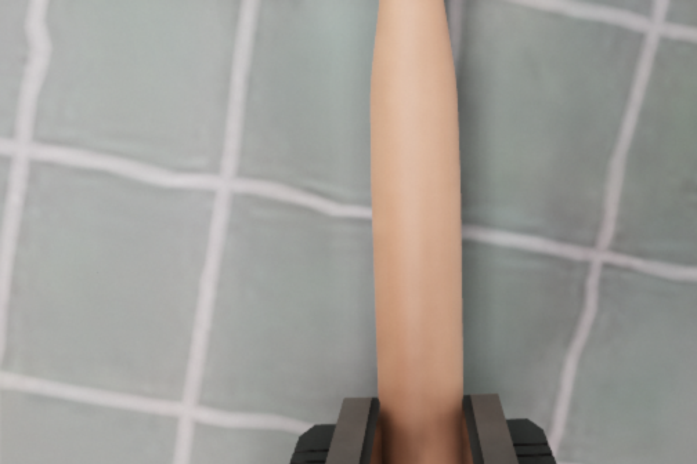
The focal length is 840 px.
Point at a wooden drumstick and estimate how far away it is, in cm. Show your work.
Pixel: (432, 348)
Endpoints: (373, 249), (461, 247)
Size in the image = √((461 - 373)² + (249 - 247)²) = 88 px
Real size ≈ 1.5 cm
Distance = focal length · real size / size in the image = 840 · 1.5 / 88 = 14.3 cm
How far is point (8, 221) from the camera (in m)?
0.165
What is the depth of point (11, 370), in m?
0.171
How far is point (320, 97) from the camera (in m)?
0.165
